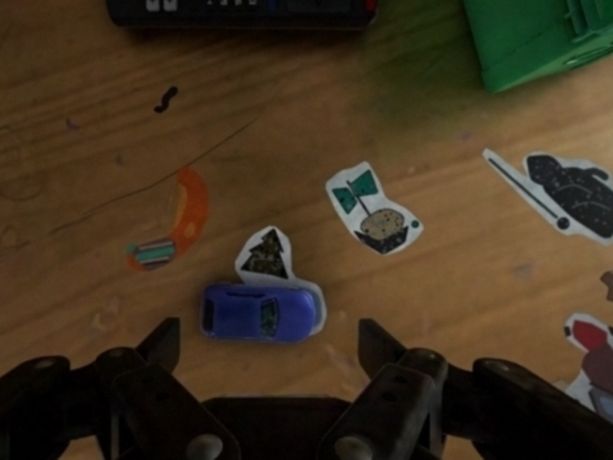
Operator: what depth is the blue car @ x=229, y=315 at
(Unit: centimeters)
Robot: 14.8 cm
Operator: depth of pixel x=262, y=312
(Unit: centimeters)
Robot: 15.1 cm
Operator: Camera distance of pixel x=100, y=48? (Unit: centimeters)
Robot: 15.6 cm
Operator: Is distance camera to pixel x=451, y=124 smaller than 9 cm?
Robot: no
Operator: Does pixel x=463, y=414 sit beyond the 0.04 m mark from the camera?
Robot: yes
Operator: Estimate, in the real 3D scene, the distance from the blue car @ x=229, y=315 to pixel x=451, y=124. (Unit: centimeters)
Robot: 17.6 cm
